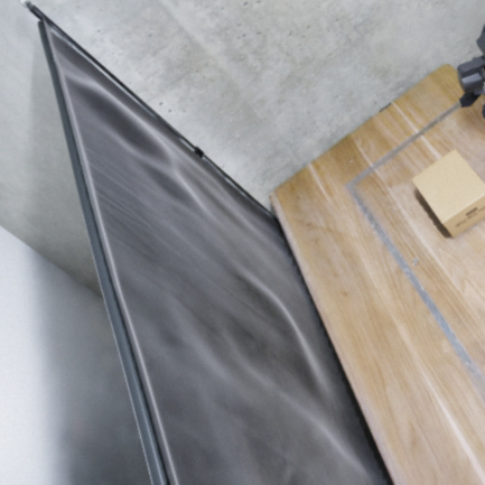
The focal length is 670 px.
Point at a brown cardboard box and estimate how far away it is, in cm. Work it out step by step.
Position in the image: (455, 198)
Edges: (432, 209), (478, 177)
Size in pixels = sqrt((478 - 432)^2 + (209 - 177)^2) = 56 px
Actual size ≈ 14.1 cm
Depth = focal length * actual size / size in pixels = 670 * 14.1 / 56 = 168.7 cm
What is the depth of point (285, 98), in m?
2.089
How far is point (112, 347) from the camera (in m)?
2.181
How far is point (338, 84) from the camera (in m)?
2.115
